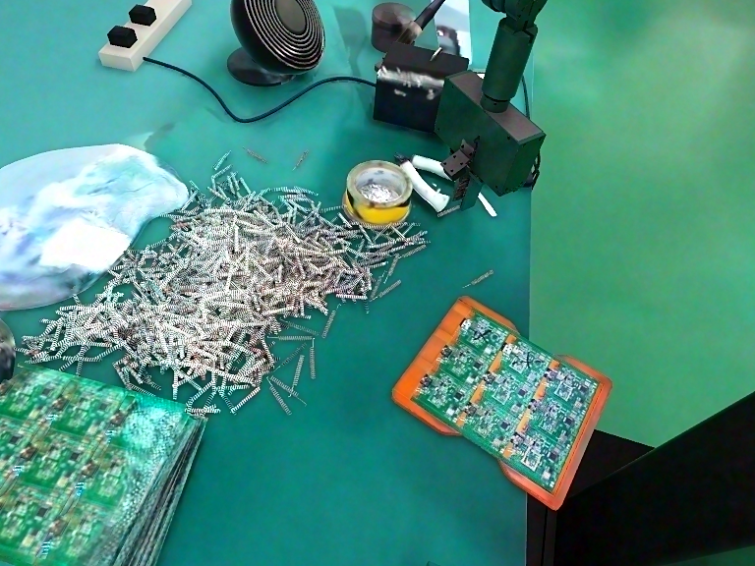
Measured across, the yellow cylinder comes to 93 mm.
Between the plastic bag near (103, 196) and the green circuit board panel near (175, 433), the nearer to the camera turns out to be the green circuit board panel.
